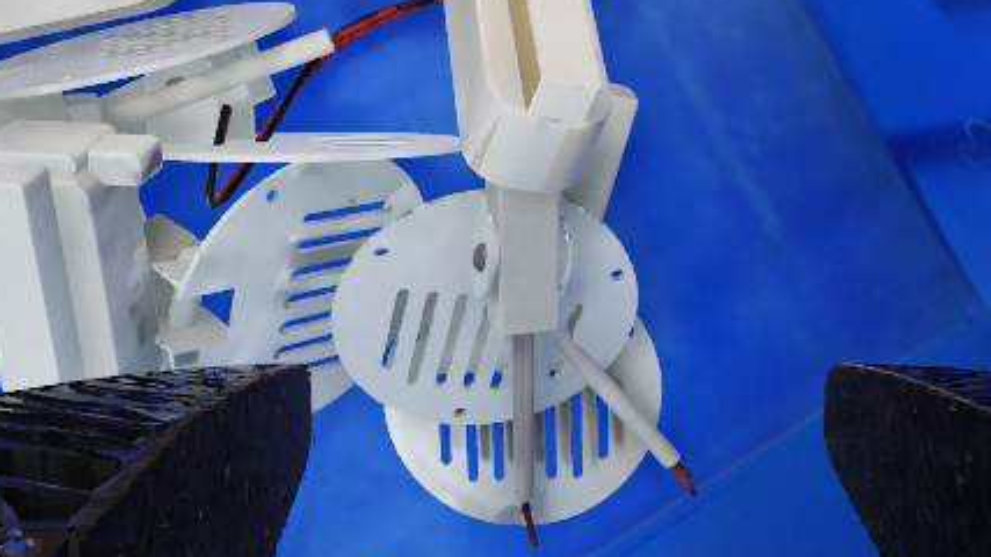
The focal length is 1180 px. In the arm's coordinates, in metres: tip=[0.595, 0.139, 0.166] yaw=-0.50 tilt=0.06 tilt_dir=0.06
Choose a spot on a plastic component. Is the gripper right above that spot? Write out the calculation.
Plastic component: pixel (514, 226)
Going straight down, the gripper lands at: (515, 260)
Gap right in the picture ~ 0.000 m
Gap up in the picture ~ 0.008 m
Picture right, in the arm's axes = (cos(yaw), sin(yaw)) = (cos(-0.50), sin(-0.50)) = (0.878, -0.479)
Picture up, in the arm's axes = (-sin(yaw), cos(yaw)) = (0.479, 0.878)
Move = gap right * picture right + gap up * picture up = 0.000 * (0.878, -0.479) + 0.008 * (0.479, 0.878) = (0.004, 0.007) m
Goal = tip + move = (0.595, 0.139) + (0.004, 0.007) = (0.599, 0.146) m
Length of the move = sqrt(0.004**2 + 0.007**2) = 0.008 m
Lined up (within 0.02 m)? 0.008 < 0.02, so yes
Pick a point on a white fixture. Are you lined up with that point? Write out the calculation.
White fixture: pixel (216, 119)
Going straight down, the gripper lands at: (515, 260)
Gap right in the picture ~ -0.065 m
Gap up in the picture ~ 0.031 m
Picture right, in the arm's axes = (cos(yaw), sin(yaw)) = (cos(-0.50), sin(-0.50)) = (0.878, -0.479)
Picture up, in the arm's axes = (-sin(yaw), cos(yaw)) = (0.479, 0.878)
Move = gap right * picture right + gap up * picture up = -0.065 * (0.878, -0.479) + 0.031 * (0.479, 0.878) = (-0.042, 0.058) m
Goal = tip + move = (0.595, 0.139) + (-0.042, 0.058) = (0.553, 0.197) m
Length of the move = sqrt((-0.042)**2 + 0.058**2) = 0.072 m
Lined up (within 0.02 m)? 0.072 >= 0.02, so no
